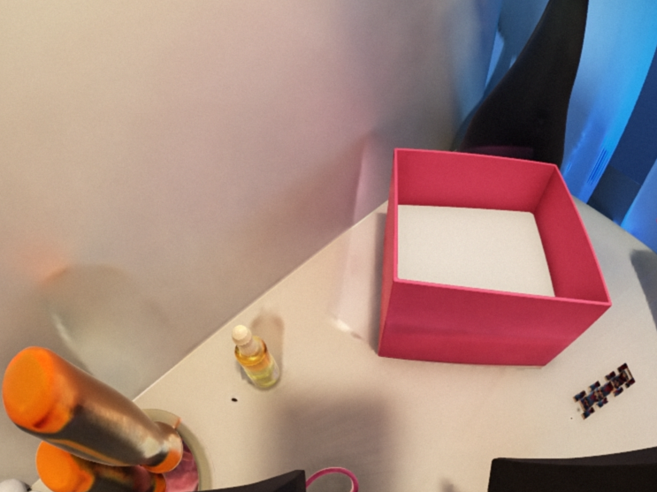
**Find the depth of the small yellow bottle @ [260, 376]. (in cm)**
The image puts the small yellow bottle @ [260, 376] at a depth of 14.9 centimeters.

**How far off is the black desk lamp @ [545, 68] from whoever took this picture? (in cm)**
The black desk lamp @ [545, 68] sits 15.6 centimeters from the camera.

**From where this photo was taken, how far away is pixel [429, 250]? (in cm)**
Pixel [429, 250] lies at roughly 17.8 centimeters from the camera.

**Work out how far pixel [417, 250] is from the camera's viewpoint. (in cm)**
Pixel [417, 250] lies at roughly 17.8 centimeters from the camera.

**Which sits in front relative to the camera, pixel [245, 237] or pixel [126, 312]?**
Of the two, pixel [245, 237] and pixel [126, 312], the one nearest the camera is pixel [126, 312].

**How far is pixel [241, 356] from where the picture was taken? (in cm)**
From where the picture was taken, pixel [241, 356] is about 13.9 centimeters away.

**Please determine whether pixel [70, 172] is closer to the camera than pixel [429, 158]. Write 1 for yes and 0 for no.**
1

